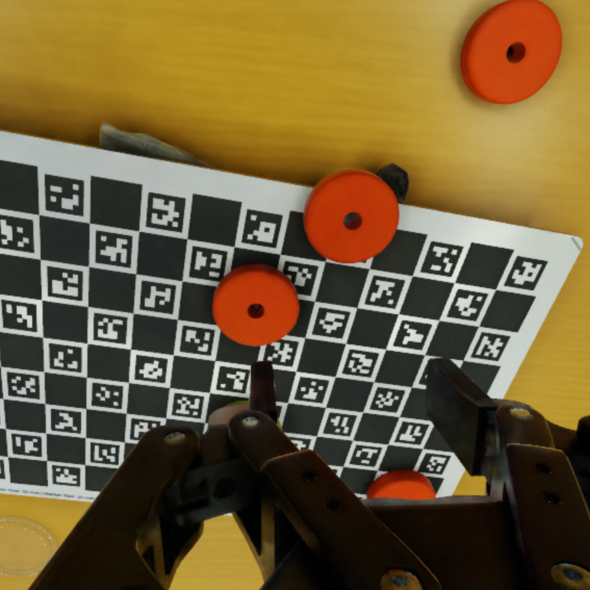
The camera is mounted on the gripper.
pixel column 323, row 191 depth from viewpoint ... 7 inches
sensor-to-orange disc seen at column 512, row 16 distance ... 7 inches
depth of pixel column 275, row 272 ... 8 inches
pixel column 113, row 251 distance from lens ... 8 inches
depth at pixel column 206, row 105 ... 8 inches
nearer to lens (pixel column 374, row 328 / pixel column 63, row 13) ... pixel column 63, row 13
